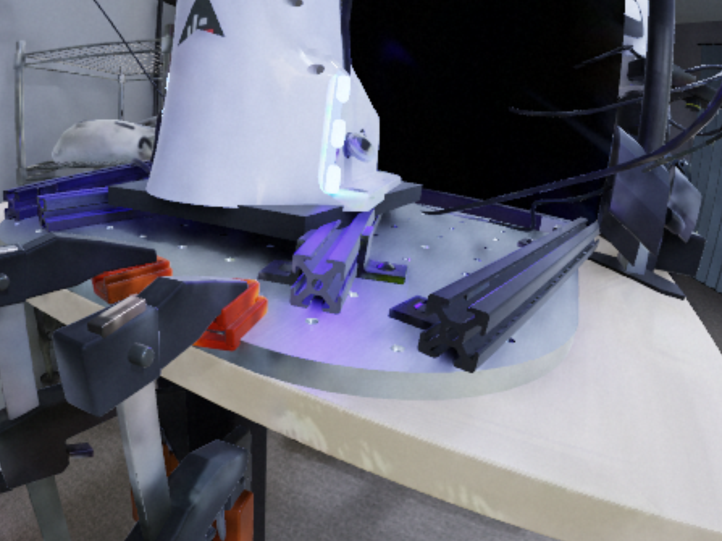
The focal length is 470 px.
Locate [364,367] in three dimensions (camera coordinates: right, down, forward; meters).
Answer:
(0.001, 0.035, 0.169)

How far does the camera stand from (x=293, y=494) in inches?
40.40

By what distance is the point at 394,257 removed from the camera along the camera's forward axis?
0.306 meters

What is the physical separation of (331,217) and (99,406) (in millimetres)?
183

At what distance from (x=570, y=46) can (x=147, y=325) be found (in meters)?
0.516

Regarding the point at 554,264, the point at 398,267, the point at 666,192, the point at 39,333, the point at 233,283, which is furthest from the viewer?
the point at 39,333

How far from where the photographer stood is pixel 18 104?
2.868ft

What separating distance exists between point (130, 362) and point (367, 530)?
1001 mm

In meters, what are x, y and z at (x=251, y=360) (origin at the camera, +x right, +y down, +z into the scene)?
(-0.043, 0.035, 0.178)

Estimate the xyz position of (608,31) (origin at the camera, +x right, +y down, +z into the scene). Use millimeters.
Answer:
(277, -266, 428)

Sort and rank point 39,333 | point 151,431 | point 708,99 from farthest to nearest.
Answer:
1. point 39,333
2. point 708,99
3. point 151,431

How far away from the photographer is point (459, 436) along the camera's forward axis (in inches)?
6.11

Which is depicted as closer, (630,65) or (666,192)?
(666,192)

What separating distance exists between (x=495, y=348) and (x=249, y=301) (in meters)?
0.105

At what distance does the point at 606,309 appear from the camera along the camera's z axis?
302 mm

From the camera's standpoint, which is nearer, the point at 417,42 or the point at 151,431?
the point at 151,431

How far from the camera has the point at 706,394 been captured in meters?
0.199

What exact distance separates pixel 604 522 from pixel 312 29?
11.19 inches

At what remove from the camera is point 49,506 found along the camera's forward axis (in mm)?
196

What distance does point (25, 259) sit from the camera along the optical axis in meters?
0.158

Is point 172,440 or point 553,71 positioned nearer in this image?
point 172,440

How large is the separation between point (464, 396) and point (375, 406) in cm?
3.8

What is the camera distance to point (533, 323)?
0.228m
